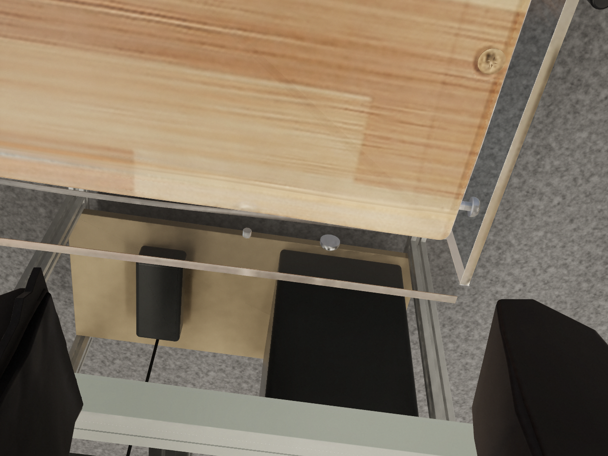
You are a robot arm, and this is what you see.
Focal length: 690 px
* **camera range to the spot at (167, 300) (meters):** 0.90
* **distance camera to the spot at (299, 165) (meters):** 0.22
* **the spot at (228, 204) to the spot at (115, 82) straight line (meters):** 0.05
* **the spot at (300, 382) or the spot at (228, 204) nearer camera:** spot at (228, 204)
